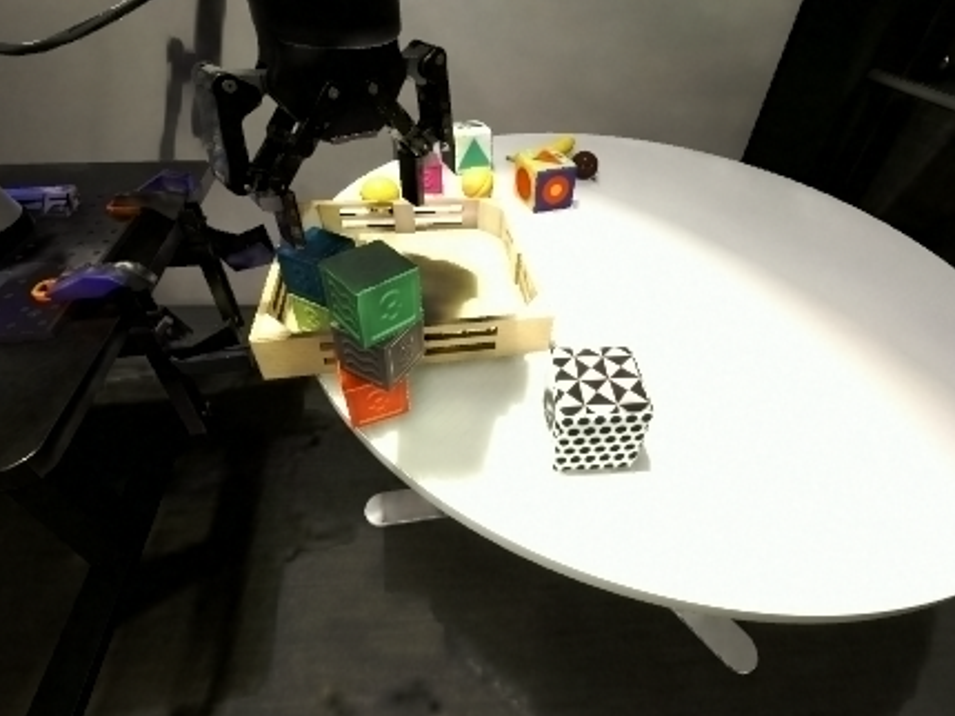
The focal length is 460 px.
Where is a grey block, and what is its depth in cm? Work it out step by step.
Position in the image: (352, 356)
Edges: (337, 357), (424, 351)
Size in pixels = sqrt((424 - 337)**2 + (357 - 351)**2) = 87 px
Physical size ~ 7.2 cm
Distance from the camera = focal length * physical size / size in pixels = 460 * 7.2 / 87 = 38.1 cm
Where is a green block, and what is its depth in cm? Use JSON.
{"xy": [360, 294], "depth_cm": 31.7}
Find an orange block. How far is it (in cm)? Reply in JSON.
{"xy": [356, 396], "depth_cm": 39.5}
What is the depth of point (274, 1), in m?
0.21
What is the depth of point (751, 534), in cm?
37.0
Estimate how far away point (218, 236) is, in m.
0.69
